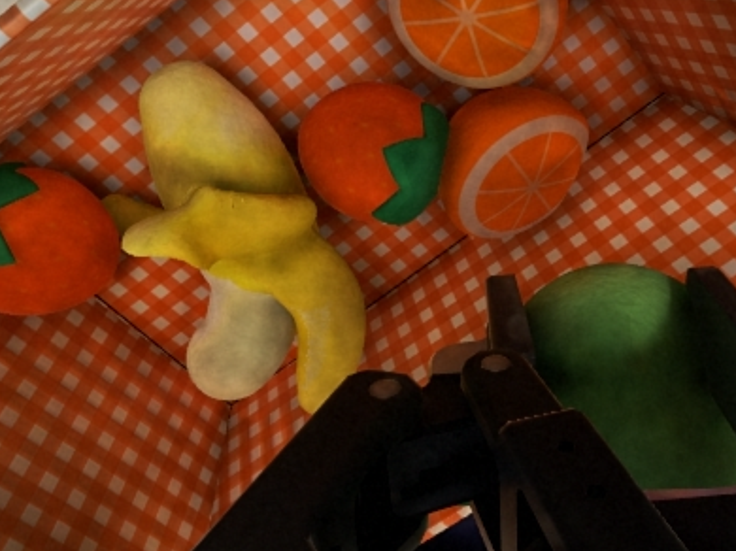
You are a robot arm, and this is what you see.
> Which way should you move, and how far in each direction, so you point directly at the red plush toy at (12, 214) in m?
left: 0.16 m; up: 0.01 m
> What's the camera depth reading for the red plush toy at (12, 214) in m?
about 0.22 m
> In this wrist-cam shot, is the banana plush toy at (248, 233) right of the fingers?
no
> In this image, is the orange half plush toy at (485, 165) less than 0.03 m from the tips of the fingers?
no
